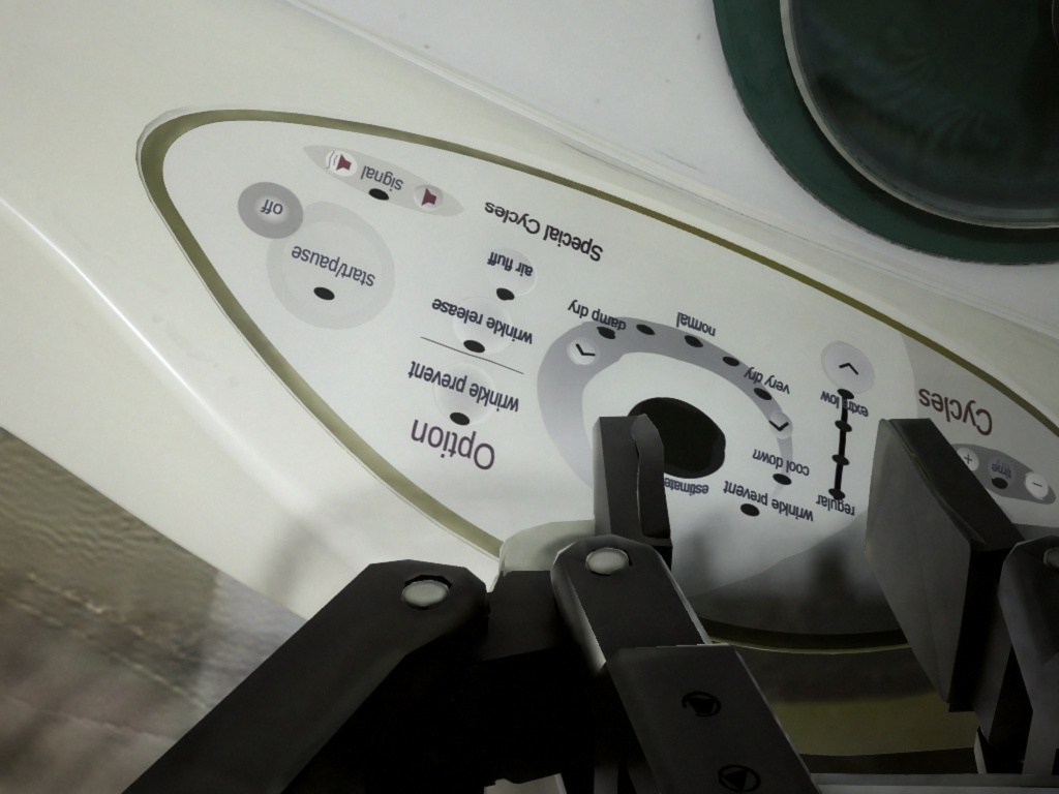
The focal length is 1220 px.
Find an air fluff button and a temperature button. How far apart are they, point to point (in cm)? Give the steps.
Air fluff button: pixel (498, 268), depth: about 38.4 cm
Temperature button: pixel (849, 367), depth: about 42.3 cm
Difference in the image plane: about 12.4 cm
Depth difference = 42.3 - 38.4 = 3.9 cm
Straight-line distance = sqrt(difference in the image plane^2 + depth difference^2) = sqrt(12.4^2 + 3.9^2) = 13.0 cm
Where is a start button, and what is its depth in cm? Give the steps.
Pixel: (320, 255)
Opposite edges: (297, 234), (367, 304)
Apparent size = sqrt((367 - 297)^2 + (304 - 234)^2) = 99 px
Real size: about 2.9 cm
Distance from the camera = focal length * real size / apparent size = 1220 * 2.9 / 99 = 35.7 cm
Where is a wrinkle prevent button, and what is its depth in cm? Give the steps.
Pixel: (467, 404)
Opposite edges: (434, 393), (497, 393)
Apparent size = 497 - 434 = 63 px
Real size: about 2.0 cm
Distance from the camera = focal length * real size / apparent size = 1220 * 2.0 / 63 = 38.7 cm
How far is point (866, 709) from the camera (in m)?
0.393
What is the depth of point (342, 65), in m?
0.386
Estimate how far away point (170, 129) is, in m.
0.357
